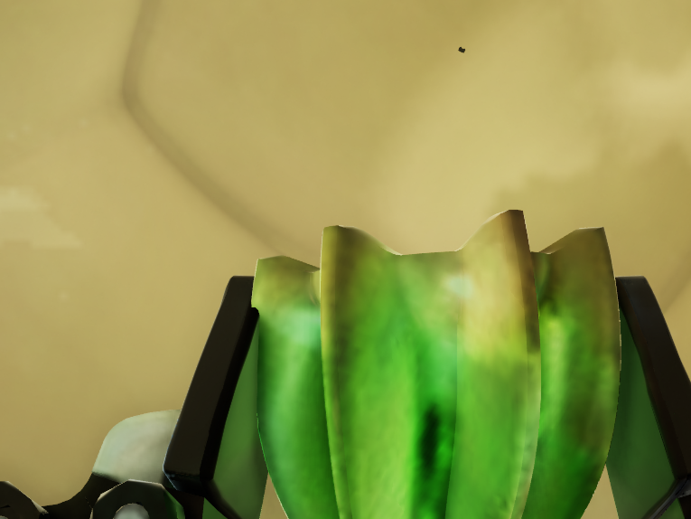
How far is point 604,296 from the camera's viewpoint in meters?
0.067

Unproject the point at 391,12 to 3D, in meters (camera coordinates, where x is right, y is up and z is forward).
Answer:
(0.011, 0.064, 0.125)

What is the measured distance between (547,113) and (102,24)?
0.129 meters

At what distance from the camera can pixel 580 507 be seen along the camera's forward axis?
0.214 ft

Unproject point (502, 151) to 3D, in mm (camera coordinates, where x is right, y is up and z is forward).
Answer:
(43, 29, 135)

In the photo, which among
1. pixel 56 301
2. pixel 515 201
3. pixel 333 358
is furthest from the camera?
pixel 515 201

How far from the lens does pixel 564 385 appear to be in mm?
68

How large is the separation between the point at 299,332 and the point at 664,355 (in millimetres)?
52

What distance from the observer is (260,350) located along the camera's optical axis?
0.076m

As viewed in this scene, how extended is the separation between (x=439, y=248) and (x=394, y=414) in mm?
98

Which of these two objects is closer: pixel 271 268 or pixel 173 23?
pixel 271 268

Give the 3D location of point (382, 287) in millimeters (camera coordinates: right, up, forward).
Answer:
(4, -3, 63)

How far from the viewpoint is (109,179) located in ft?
0.481

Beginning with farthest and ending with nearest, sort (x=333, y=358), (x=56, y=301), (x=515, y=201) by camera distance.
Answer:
1. (x=515, y=201)
2. (x=56, y=301)
3. (x=333, y=358)

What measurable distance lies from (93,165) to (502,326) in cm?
13.3

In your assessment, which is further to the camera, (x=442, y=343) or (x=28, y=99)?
(x=28, y=99)

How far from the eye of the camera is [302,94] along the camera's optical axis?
14.3 cm

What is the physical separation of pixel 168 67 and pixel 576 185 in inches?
5.05

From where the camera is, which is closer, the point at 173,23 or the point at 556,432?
the point at 556,432

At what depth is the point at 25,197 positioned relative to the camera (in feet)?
0.407

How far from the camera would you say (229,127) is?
0.509 ft

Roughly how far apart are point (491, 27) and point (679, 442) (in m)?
0.107

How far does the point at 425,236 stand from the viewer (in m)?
0.155
